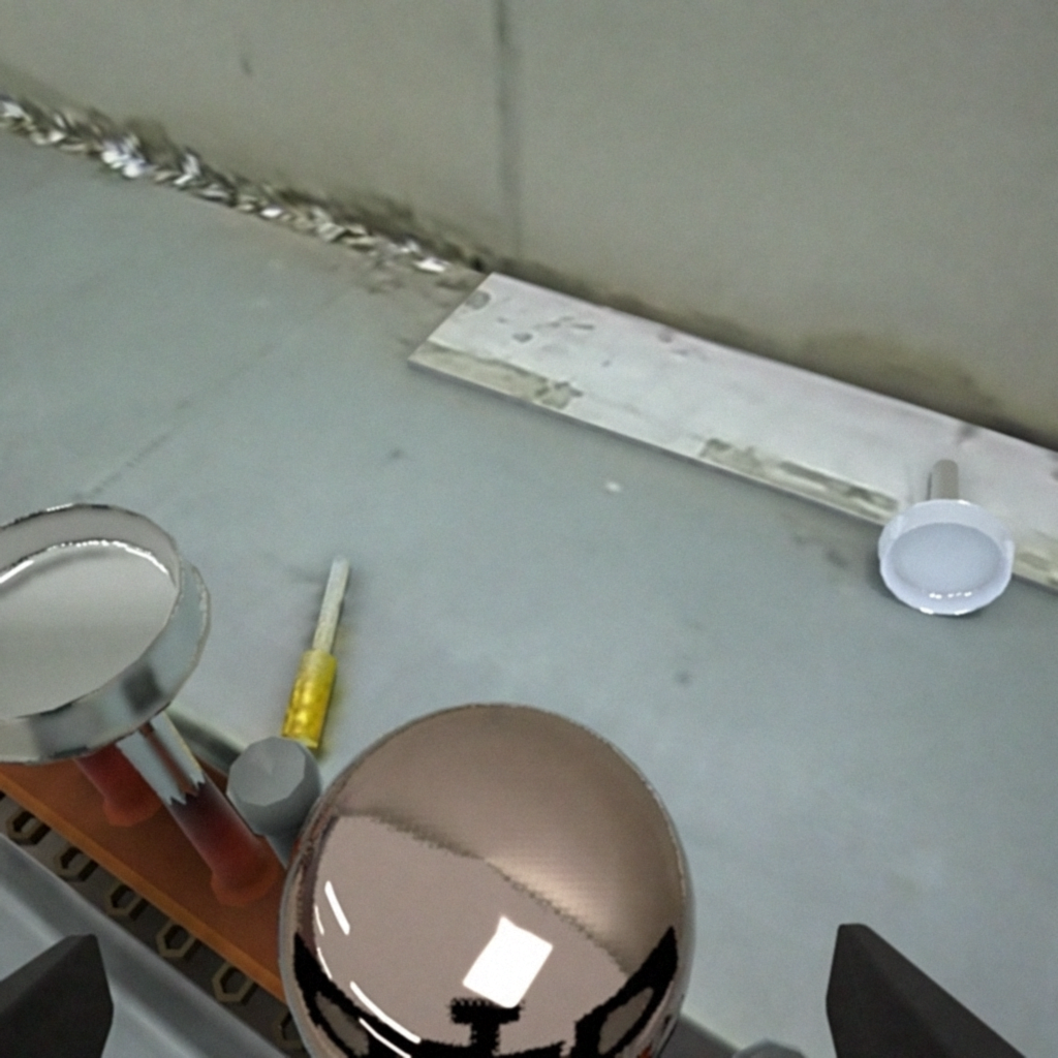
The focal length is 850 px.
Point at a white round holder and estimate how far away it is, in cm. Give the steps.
Location: (943, 576)
Opposite edges: (890, 589), (988, 512)
Span in the image = √((988 - 890)² + (589 - 512)²) = 125 px
Actual span ≈ 5.3 cm
Depth = focal length × actual span / span in the image = 850 × 5.3 / 125 = 36.0 cm
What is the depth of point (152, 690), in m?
0.160
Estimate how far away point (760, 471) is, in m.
0.438
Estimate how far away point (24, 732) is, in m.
0.149
